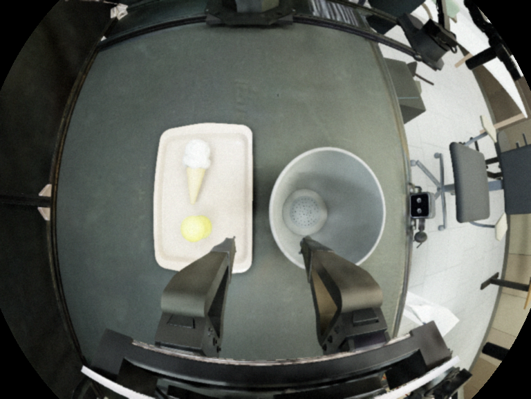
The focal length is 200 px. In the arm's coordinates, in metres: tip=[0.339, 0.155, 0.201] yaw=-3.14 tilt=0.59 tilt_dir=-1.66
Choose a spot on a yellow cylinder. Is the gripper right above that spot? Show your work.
Yellow cylinder: at (194, 227)
Spot straight below the gripper: (261, 228)
Error right in the picture ≈ -0.082 m
Error up in the picture ≈ 0.003 m
Picture right, in the arm's axes = (cos(yaw), sin(yaw)) = (cos(-3.14), sin(-3.14)) = (-1.000, -0.002)
Picture up, in the arm's axes = (-sin(yaw), cos(yaw)) = (0.002, -1.000)
Move = error right × picture right + error up × picture up = -0.082 × (-1.000, -0.002) + 0.003 × (0.002, -1.000) = (0.082, -0.003) m
Goal = tip + move = (0.339, 0.155) + (0.082, -0.003) = (0.421, 0.152) m
Length of the move = √(0.082² + (-0.003)²) = 0.082 m
Lined up (within 0.02 m)? 0.082 ≥ 0.02, so no
